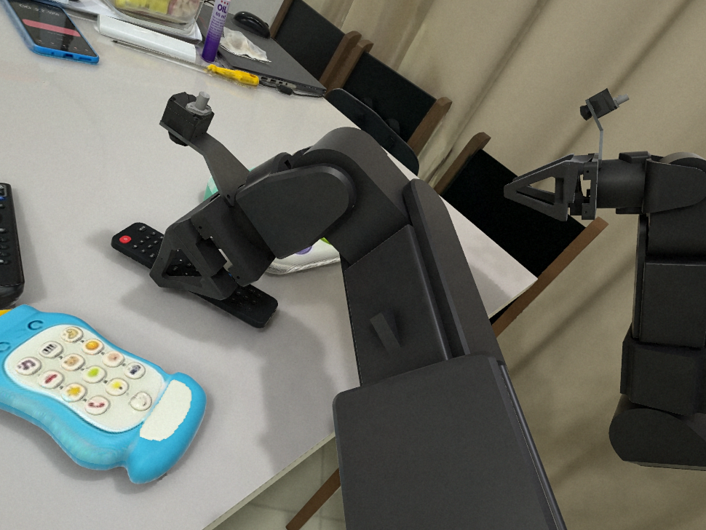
**Question:** Please tell me the depth of the blue toy phone at (157, 413) as seen from the camera.
a: 96 mm b: 136 mm c: 191 mm d: 269 mm
**Answer:** d

**Question:** How far does the camera sit from the yellow screwdriver at (244, 80)?
a: 1302 mm b: 820 mm c: 2068 mm
**Answer:** b

**Question:** From where the camera is, is the surface at (386, 485) the more distant one compared to the crumpled white wipe at (236, 37)?
a: Yes b: No
**Answer:** b

**Question:** What is the direct line distance between the surface at (386, 485) and the blue toy phone at (157, 413)?
a: 107 mm b: 162 mm
**Answer:** b

**Question:** Can you tell how much farther the camera is from the white half-round bar at (123, 31) than from the blue cased smartphone at (65, 36)?
a: 316 mm b: 180 mm c: 102 mm
**Answer:** c

**Question:** What is the Euclidean distance between the blue cased smartphone at (65, 36) and the yellow screwdriver at (244, 80)?
a: 145 mm b: 286 mm c: 73 mm d: 565 mm
**Answer:** b

**Question:** Which is closest to the camera between the surface at (125, 521) and the surface at (257, 103)?
a: the surface at (125, 521) b: the surface at (257, 103)
**Answer:** a

**Question:** Camera-to-surface at (704, 161) range?
a: 1495 mm b: 435 mm c: 806 mm d: 234 mm
**Answer:** b

